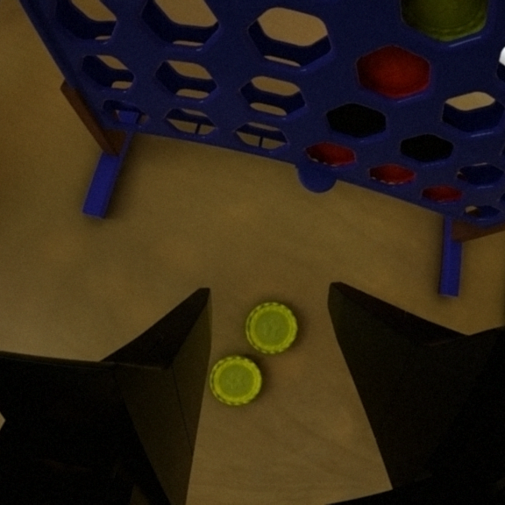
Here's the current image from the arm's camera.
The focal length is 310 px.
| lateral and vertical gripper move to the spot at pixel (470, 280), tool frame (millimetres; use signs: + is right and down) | (183, 42) |
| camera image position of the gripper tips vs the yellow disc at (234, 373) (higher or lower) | higher |
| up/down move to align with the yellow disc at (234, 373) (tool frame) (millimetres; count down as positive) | 79 |
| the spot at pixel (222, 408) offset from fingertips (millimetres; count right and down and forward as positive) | (-22, 103, 35) |
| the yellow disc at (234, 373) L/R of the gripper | left |
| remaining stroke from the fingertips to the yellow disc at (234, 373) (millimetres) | 44 |
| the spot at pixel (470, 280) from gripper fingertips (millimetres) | 205 |
